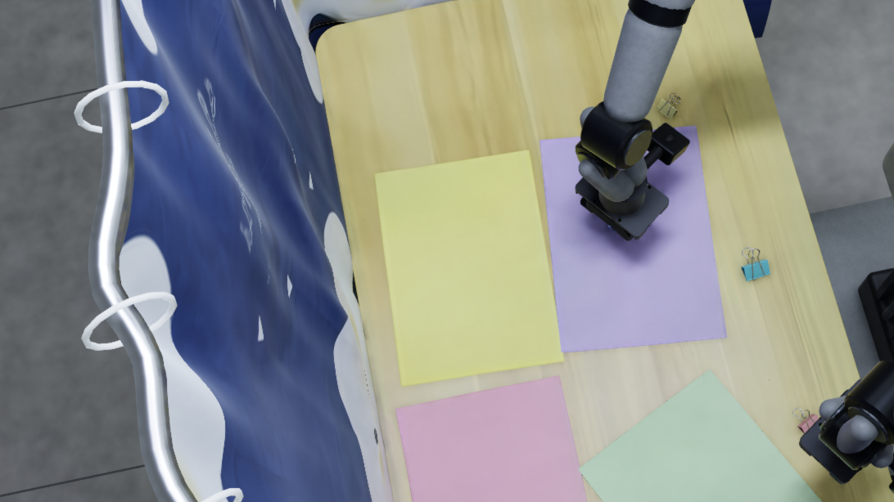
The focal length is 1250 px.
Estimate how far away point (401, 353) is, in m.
1.599
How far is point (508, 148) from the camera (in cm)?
168.6
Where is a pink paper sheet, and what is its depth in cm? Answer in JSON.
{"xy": [522, 451], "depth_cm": 154.8}
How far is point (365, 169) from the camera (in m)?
1.688
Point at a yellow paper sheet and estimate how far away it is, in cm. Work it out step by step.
Pixel: (463, 262)
Endpoints: (449, 161), (482, 373)
Span in pixels = √((482 − 449)² + (373 − 161)²) = 215 px
Physical span ≈ 29.4 cm
Distance from the camera = focal length × physical span ÷ span in pixels = 1250 × 29.4 ÷ 215 = 170.9 cm
